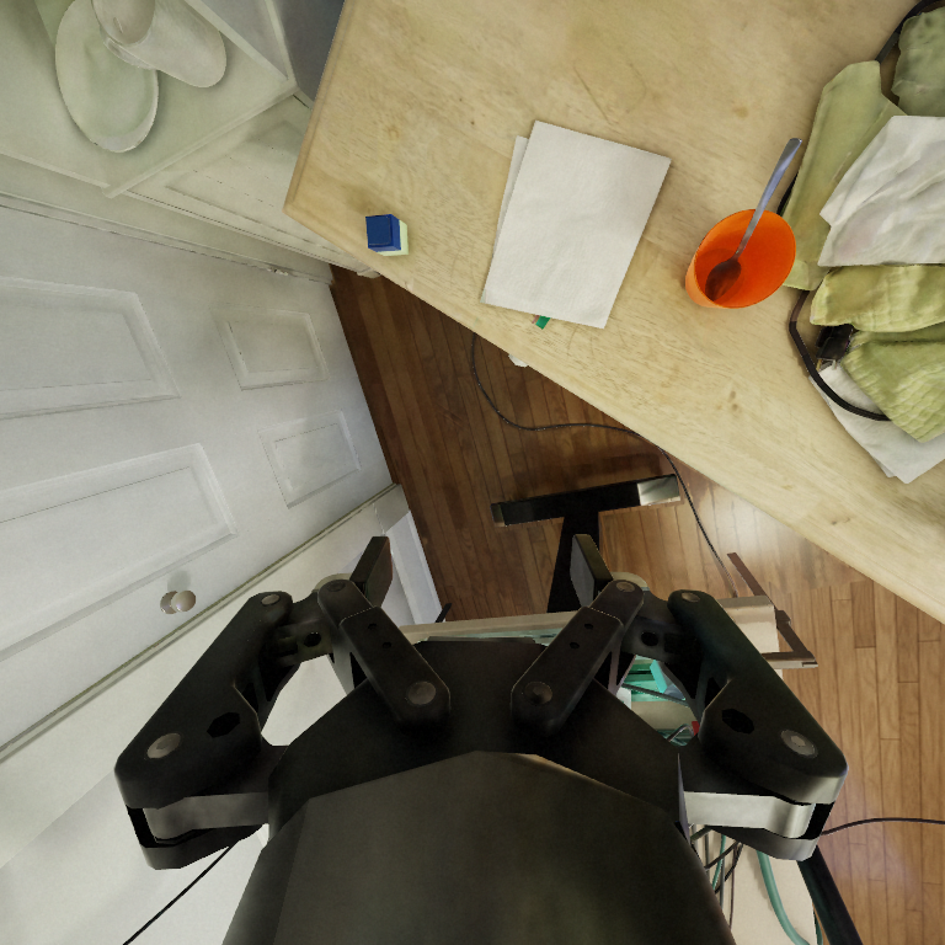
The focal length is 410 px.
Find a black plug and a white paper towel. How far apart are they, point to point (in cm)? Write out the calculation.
Black plug: pixel (828, 340), depth ≈ 39.7 cm
White paper towel: pixel (597, 195), depth ≈ 42.5 cm
Offset in the image plane ≈ 27.2 cm
Depth offset = 42.5 - 39.7 = 2.8 cm
Distance = sqrt(offset in the image plane^2 + depth offset^2) = sqrt(27.2^2 + 2.8^2) = 27.3 cm
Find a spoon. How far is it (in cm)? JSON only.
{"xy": [725, 278], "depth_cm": 40.3}
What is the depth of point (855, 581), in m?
1.321
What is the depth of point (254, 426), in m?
1.049
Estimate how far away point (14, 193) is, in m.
0.661
